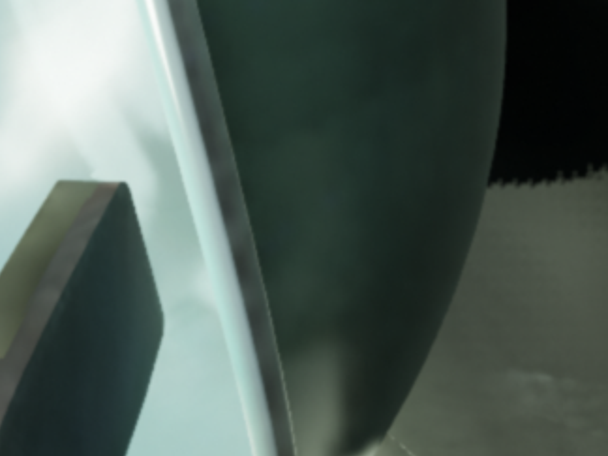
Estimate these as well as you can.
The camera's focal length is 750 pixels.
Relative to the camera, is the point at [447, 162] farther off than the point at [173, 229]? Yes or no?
no
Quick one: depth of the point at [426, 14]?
6.8 cm
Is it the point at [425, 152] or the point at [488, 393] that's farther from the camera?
the point at [488, 393]
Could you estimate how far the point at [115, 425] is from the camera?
7.0 cm
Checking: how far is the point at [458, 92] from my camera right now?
7.8 cm
